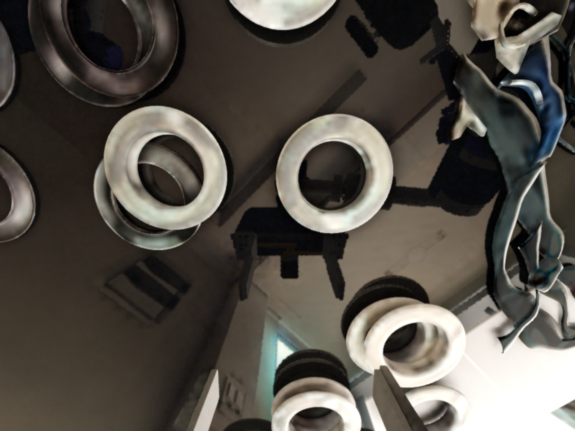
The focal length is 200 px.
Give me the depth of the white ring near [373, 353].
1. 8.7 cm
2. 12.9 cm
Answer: 2
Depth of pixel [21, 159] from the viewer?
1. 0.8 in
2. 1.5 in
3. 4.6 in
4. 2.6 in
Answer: 3
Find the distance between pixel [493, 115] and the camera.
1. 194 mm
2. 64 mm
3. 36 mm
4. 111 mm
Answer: 4
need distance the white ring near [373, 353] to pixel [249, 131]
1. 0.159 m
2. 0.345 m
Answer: 1
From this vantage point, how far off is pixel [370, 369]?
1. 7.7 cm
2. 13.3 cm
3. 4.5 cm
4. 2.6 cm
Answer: 2
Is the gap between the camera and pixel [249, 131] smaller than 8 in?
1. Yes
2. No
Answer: 1
